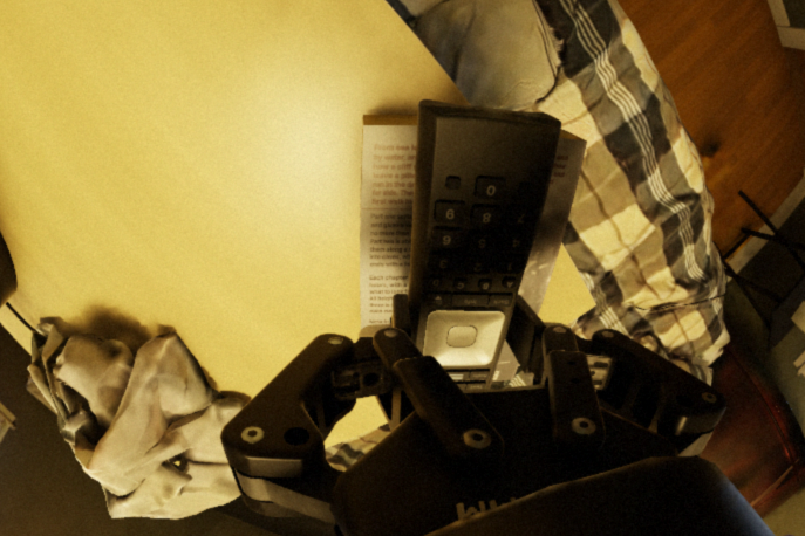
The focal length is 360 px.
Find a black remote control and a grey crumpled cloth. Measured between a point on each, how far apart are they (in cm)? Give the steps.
Black remote control: pixel (492, 233), depth ~ 12.5 cm
Grey crumpled cloth: pixel (137, 407), depth ~ 18.3 cm
Offset in the image plane ~ 25.3 cm
Depth offset = 18.3 - 12.5 = 5.8 cm
Distance = sqrt(offset in the image plane**2 + depth offset**2) = sqrt(25.3**2 + 5.8**2) = 26.0 cm
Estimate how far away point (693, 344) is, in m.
0.89
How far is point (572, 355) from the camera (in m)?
0.10
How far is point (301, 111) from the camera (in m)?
0.17
